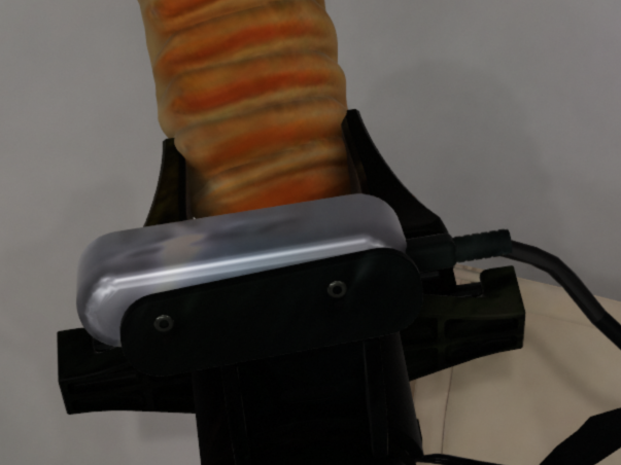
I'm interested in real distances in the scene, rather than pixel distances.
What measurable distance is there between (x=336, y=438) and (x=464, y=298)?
2.80 inches

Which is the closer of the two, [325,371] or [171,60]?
[325,371]

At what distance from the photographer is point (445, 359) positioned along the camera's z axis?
569mm

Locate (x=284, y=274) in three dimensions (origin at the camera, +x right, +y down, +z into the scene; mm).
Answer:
(-7, 11, 468)

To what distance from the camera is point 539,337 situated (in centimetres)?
70.3

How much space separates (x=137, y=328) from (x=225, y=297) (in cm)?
2.4

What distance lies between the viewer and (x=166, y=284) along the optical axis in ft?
1.543

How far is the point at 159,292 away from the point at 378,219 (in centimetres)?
6.1

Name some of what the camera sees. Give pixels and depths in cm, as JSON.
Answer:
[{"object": "long bread", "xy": [267, 73], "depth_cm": 59.2}]

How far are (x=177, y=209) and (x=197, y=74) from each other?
5.0 centimetres

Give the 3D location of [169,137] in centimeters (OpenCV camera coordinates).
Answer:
(-4.8, -3.2, 61.0)

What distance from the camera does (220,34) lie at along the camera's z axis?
596 mm

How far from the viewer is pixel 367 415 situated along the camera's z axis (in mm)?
510

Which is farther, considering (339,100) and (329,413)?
(339,100)

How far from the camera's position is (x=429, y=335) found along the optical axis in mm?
559

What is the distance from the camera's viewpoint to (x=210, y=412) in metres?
0.523

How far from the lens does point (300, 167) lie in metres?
0.590

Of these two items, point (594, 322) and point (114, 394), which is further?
point (114, 394)
